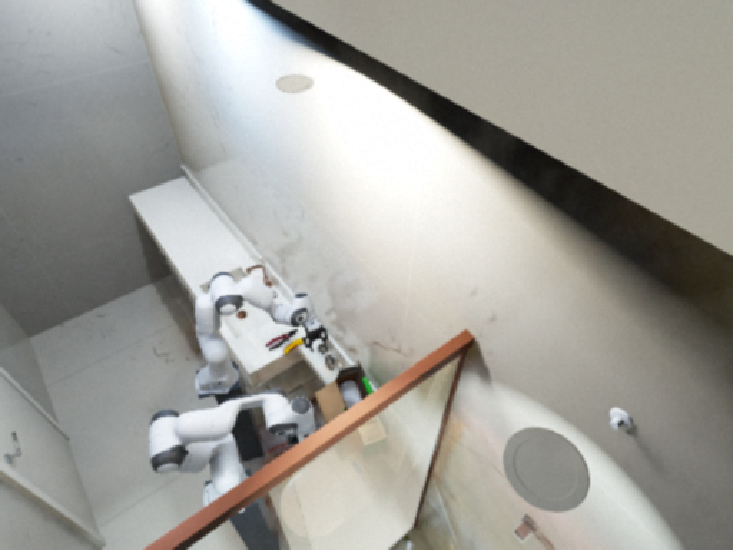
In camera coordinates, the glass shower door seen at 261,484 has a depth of four feet.
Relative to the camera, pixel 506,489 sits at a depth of six feet.
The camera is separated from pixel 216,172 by ten feet.
